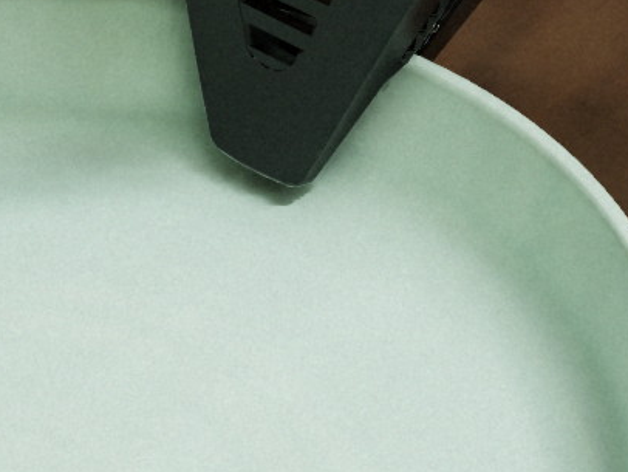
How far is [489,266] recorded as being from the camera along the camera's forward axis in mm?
469

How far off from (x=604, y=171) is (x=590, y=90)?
1.10 inches

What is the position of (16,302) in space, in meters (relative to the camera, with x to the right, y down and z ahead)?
(-0.036, 0.008, 0.479)

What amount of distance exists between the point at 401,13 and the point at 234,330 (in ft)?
0.139

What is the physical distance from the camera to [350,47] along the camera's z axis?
47.1 centimetres

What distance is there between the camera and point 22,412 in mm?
462

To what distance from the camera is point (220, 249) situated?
1.582 ft

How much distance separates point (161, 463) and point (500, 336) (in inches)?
1.70

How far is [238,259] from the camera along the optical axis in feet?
1.576

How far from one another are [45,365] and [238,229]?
33mm

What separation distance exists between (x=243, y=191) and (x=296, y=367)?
0.036m

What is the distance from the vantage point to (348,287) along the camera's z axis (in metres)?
0.474

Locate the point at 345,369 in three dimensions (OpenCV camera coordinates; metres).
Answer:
(0.004, 0.015, 0.461)

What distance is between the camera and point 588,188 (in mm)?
452

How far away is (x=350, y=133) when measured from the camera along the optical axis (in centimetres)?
48.5

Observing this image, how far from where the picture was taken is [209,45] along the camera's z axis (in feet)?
1.591

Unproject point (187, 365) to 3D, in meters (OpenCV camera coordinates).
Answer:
(-0.015, 0.015, 0.465)
